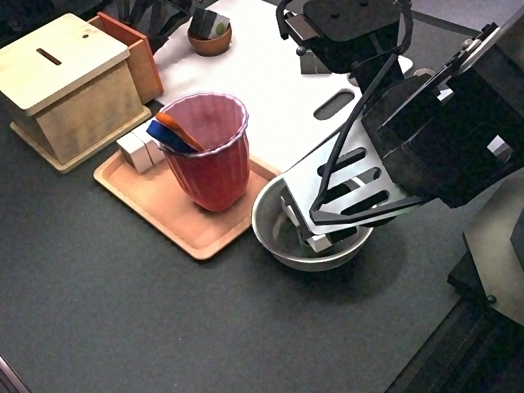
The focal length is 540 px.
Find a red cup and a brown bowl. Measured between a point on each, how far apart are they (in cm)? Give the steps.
Red cup: at (226, 154), depth ≈ 54.4 cm
Brown bowl: at (223, 45), depth ≈ 81.1 cm
Offset across the image ≈ 18.5 cm
Depth offset = 81.1 − 54.4 = 26.7 cm
Total distance = √(offset across the image² + depth offset²) = √(18.5² + 26.7²) = 32.5 cm
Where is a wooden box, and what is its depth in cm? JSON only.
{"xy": [56, 89], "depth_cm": 63.5}
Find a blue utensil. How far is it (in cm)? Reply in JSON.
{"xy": [161, 132], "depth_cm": 48.5}
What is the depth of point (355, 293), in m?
0.532
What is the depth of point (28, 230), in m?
0.645
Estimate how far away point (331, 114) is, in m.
0.709
